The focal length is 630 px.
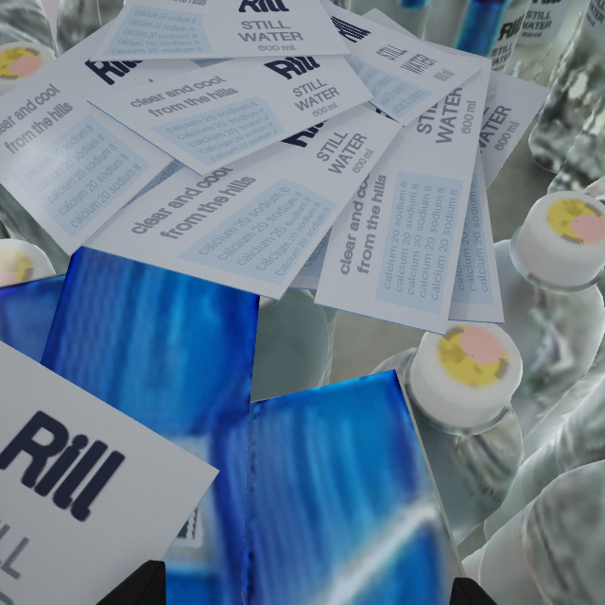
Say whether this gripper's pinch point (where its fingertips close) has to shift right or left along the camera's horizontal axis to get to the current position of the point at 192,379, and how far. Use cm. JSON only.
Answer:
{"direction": "left", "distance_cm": 2.6}

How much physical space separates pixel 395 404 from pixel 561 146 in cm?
45.4

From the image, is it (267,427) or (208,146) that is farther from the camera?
(208,146)

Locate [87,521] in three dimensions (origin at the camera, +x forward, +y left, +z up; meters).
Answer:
(0.117, 0.040, -0.040)

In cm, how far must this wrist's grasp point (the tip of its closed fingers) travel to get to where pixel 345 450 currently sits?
4.1

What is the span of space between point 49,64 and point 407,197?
12.1 cm

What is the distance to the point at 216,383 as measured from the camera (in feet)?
0.485

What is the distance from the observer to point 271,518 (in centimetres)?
13.4

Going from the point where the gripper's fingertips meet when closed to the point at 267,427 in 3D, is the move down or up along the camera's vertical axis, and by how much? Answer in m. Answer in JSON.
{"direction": "up", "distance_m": 0.022}

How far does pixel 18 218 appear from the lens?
25.9 centimetres

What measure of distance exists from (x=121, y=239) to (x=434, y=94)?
11.0 centimetres

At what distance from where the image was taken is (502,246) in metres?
0.230

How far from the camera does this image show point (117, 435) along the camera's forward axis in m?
0.126

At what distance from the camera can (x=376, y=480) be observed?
0.458ft

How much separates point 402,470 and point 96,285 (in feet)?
0.290

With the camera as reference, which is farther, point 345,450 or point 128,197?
point 128,197

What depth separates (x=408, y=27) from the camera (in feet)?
1.436

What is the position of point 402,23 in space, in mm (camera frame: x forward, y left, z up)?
(433, -68, 192)

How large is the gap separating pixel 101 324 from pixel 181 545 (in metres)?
0.058

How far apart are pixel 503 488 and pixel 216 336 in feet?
0.355

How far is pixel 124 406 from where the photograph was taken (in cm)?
14.4

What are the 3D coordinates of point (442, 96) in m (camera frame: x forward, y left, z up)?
(0.202, -0.045, 0.066)

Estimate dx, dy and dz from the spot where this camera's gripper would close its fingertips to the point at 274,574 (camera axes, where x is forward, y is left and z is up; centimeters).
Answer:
(2.1, 0.6, -0.5)

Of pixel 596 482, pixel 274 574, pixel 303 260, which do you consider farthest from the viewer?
pixel 596 482

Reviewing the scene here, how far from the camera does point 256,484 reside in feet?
0.453

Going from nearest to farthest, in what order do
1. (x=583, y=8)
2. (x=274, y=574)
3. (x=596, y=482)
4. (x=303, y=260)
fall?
(x=274, y=574) → (x=303, y=260) → (x=596, y=482) → (x=583, y=8)

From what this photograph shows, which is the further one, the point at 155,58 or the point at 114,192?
the point at 155,58
